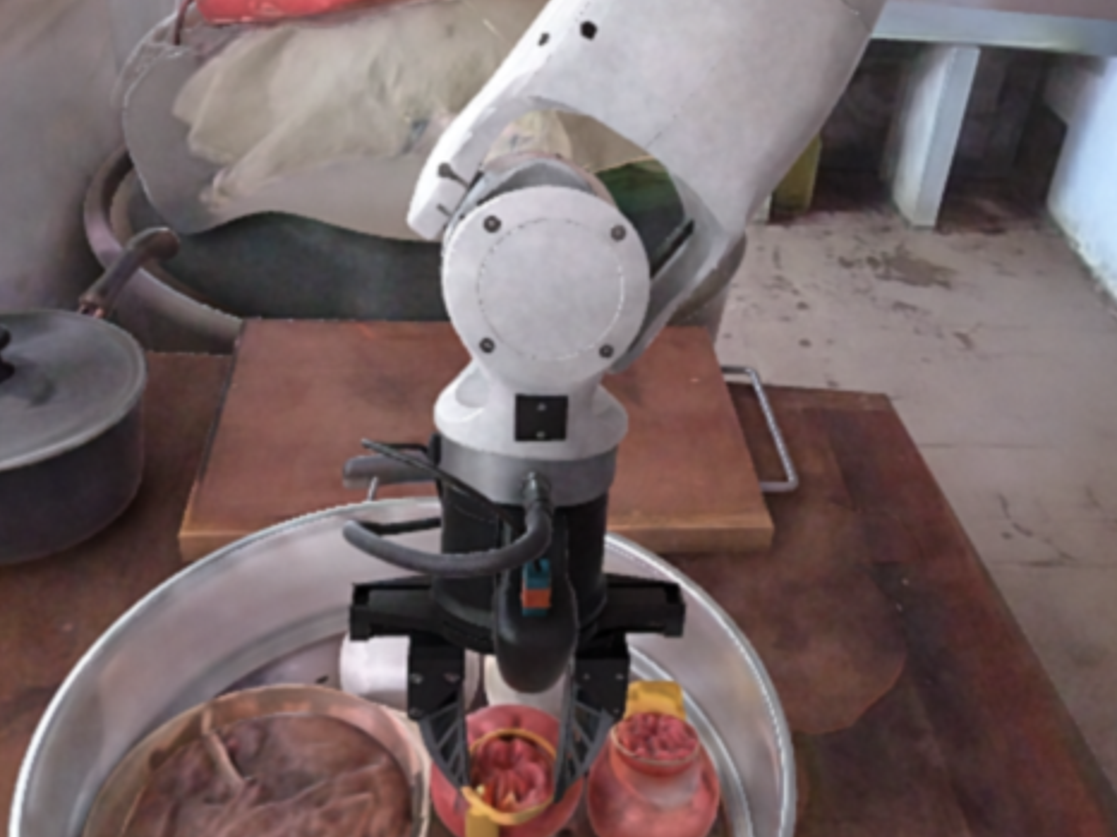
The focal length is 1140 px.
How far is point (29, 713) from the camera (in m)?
0.63
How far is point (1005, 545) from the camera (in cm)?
210.6
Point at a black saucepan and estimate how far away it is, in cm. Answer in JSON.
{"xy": [32, 514], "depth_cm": 69.7}
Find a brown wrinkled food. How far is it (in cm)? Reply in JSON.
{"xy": [284, 823], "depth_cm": 55.6}
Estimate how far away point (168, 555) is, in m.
0.74
